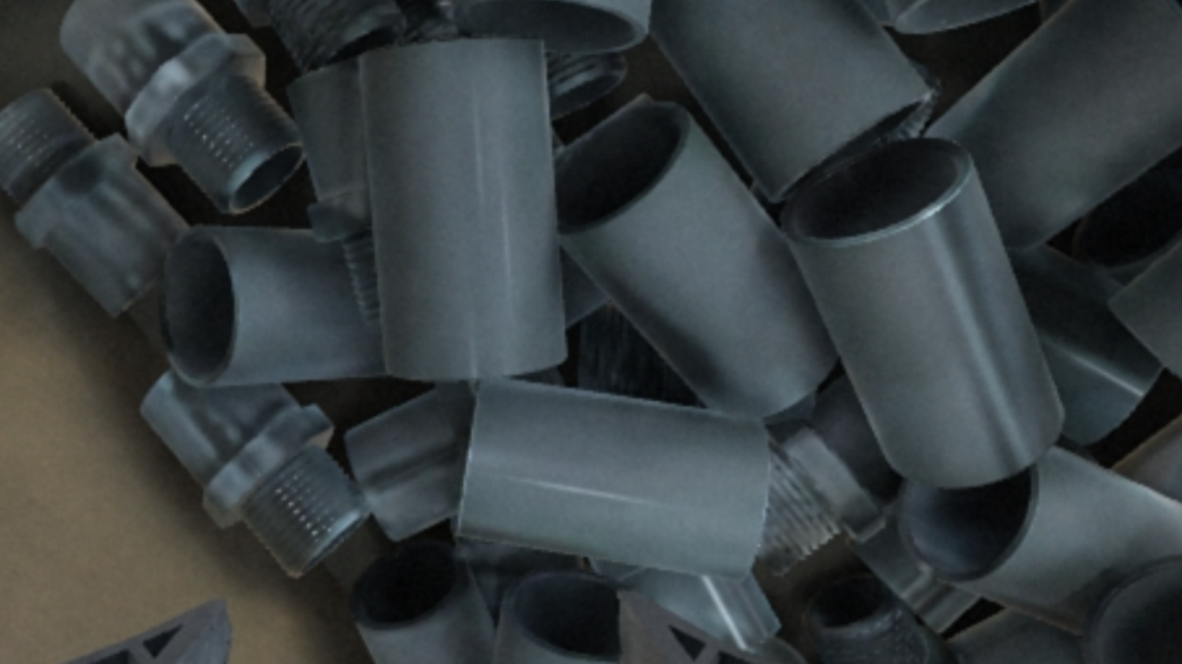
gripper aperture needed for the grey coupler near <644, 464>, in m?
0.027 meters wide.

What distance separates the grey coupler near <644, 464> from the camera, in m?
I'd say 0.185 meters.

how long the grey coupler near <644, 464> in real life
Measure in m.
Best guess, 0.048 meters.

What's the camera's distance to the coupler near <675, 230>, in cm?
Somewhere near 17.0 centimeters.

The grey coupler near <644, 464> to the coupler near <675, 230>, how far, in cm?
Close to 4.0 centimeters.

